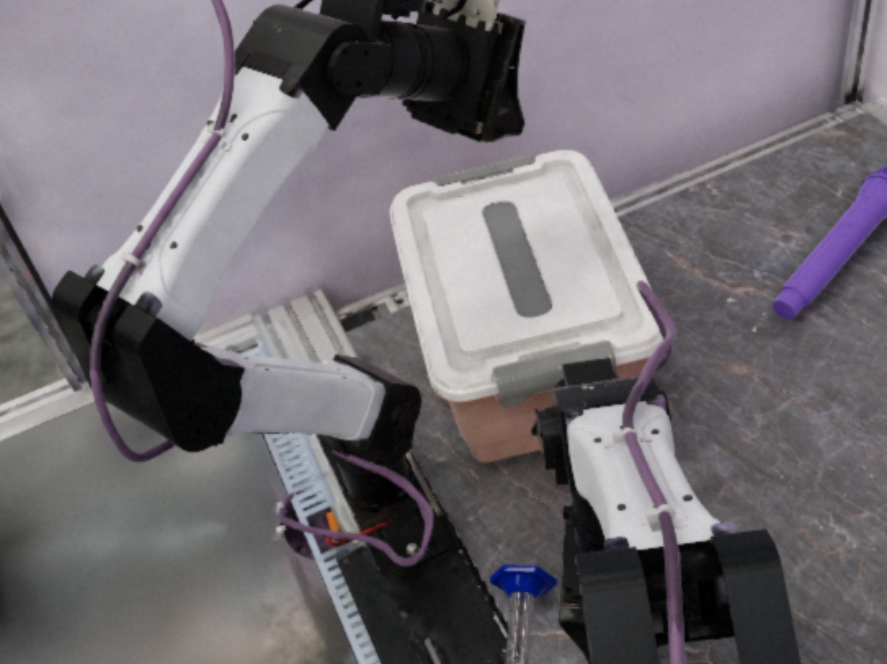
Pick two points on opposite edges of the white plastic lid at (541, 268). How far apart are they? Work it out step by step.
Actual size ≈ 21.5 cm
Edges: (410, 301), (631, 246)
Size in pixels = sqrt((631 - 410)^2 + (301 - 246)^2) = 228 px
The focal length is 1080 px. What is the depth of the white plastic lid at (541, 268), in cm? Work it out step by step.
Depth = focal length * actual size / size in pixels = 1080 * 21.5 / 228 = 101.8 cm
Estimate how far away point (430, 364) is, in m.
0.972
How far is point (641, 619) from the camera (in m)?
0.490
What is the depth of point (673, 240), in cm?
123.3
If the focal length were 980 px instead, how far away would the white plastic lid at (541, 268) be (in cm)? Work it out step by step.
Depth = focal length * actual size / size in pixels = 980 * 21.5 / 228 = 92.4 cm
